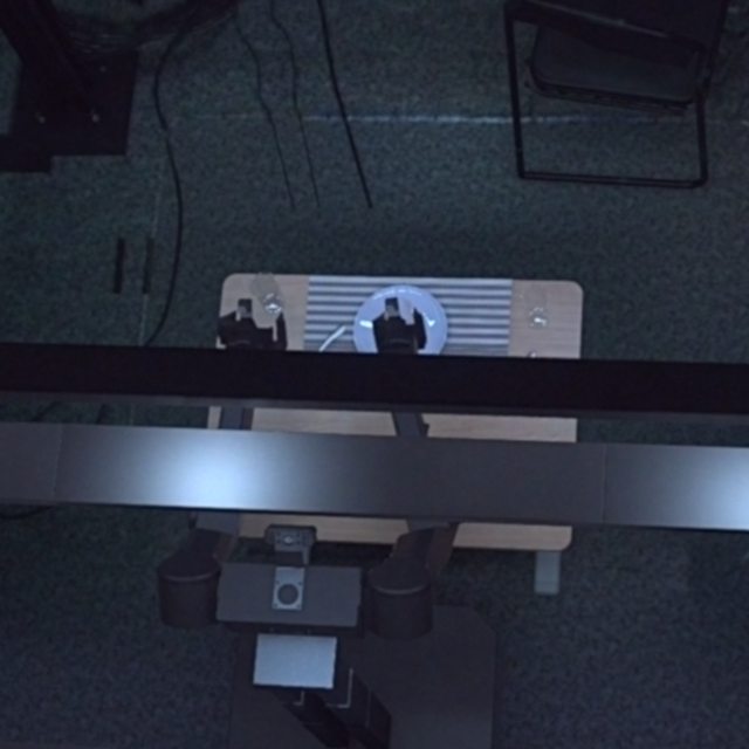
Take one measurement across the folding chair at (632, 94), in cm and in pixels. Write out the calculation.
True size ≈ 49.5 cm
Edge pixels: (510, 94), (708, 94)
Size in pixels = 708 - 510 = 198 px
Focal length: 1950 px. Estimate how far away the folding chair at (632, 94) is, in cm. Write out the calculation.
Distance = focal length * true size / size in pixels = 1950 * 49.5 / 198 = 487.5 cm
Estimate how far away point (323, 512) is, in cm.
257.5
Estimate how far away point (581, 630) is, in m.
4.693
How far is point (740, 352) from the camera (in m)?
4.867
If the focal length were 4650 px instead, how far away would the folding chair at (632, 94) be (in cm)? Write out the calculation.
Distance = focal length * true size / size in pixels = 4650 * 49.5 / 198 = 1162.5 cm
